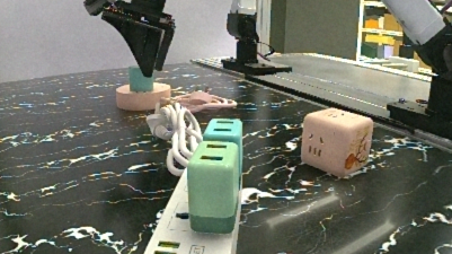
Prompt: Tell me which of the green block at (222, 180) and the pink round power strip at (160, 92) is more distant from the lens.
Response: The pink round power strip

Prompt: Work out how far the coiled white cable at (158, 128) is from the camera's viewpoint.
Response: 42 centimetres

Prompt: Determine the length of the green block at (222, 180).
Response: 6 centimetres

